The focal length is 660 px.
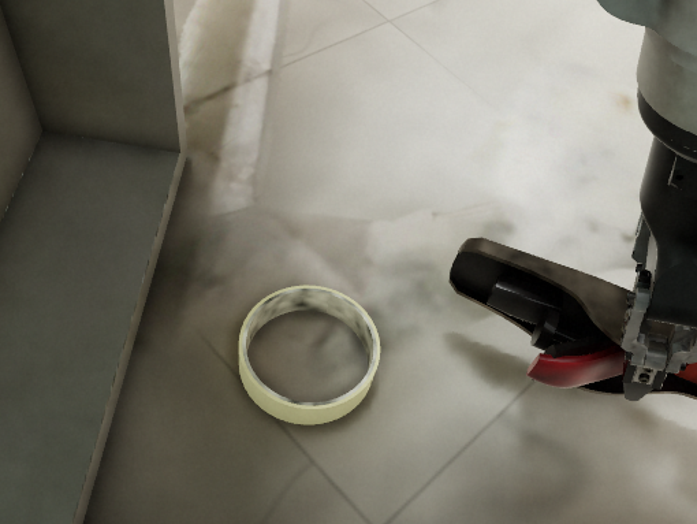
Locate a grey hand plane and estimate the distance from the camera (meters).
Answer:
(558,294), 0.370 meters

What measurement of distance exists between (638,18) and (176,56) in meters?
0.29

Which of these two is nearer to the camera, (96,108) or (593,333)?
(593,333)

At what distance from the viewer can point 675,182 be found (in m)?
0.25

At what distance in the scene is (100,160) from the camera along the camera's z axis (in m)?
0.46

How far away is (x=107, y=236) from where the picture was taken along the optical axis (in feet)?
1.39

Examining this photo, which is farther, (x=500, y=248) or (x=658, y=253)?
(x=500, y=248)

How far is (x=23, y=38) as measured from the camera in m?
0.41

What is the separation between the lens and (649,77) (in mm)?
227

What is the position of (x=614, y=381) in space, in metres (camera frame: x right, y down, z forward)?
(0.161, 0.072, 0.383)

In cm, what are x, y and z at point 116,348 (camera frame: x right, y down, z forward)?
(-12.8, 4.9, 38.0)

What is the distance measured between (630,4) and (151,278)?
1.043 feet

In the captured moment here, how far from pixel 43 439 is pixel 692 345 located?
0.32 m

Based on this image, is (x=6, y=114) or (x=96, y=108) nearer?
(x=6, y=114)

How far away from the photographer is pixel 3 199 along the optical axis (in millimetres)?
420

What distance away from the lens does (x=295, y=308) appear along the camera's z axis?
0.43m

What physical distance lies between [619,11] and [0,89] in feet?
1.12

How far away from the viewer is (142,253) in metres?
0.42

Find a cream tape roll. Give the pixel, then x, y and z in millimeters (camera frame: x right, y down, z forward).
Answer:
(278,405), at (-39, 81, 371)
